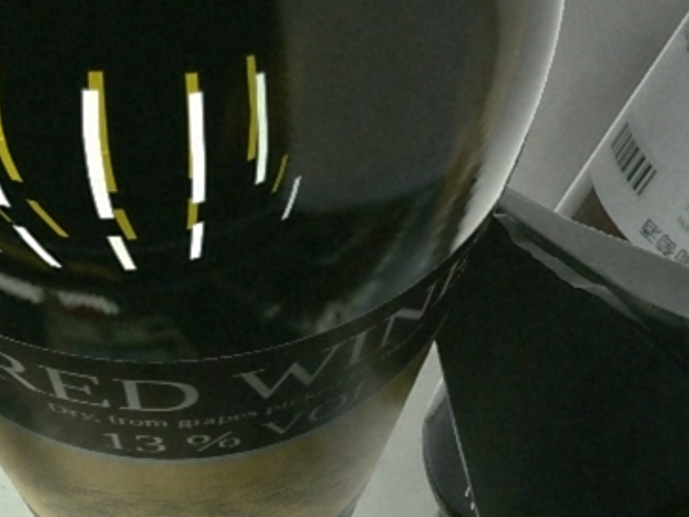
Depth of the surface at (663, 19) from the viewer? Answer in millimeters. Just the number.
255
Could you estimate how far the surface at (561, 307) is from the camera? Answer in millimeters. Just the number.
102
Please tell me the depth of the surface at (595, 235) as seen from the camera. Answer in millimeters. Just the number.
111
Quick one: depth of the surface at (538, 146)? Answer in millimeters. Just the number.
284
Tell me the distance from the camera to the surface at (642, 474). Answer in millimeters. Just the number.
90
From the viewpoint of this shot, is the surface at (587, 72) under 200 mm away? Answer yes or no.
no
